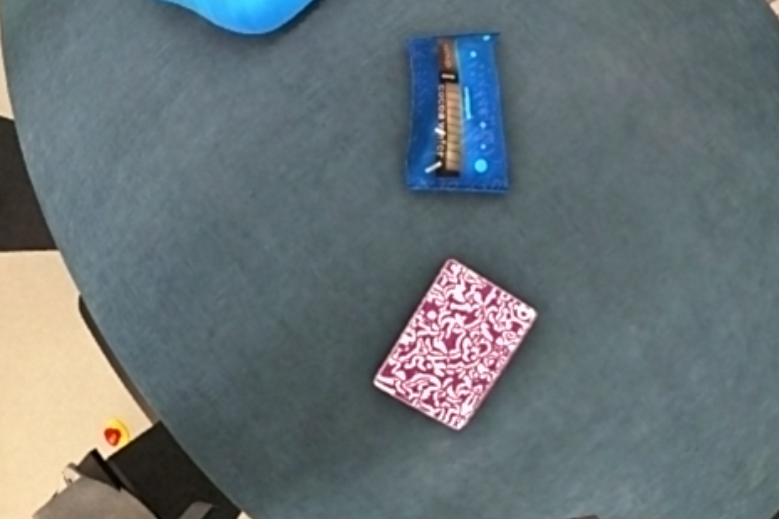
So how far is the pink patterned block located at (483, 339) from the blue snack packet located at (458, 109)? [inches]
5.5

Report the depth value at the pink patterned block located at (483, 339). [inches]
9.2

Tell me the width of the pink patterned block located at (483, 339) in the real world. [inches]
2.5

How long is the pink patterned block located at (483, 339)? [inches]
3.5

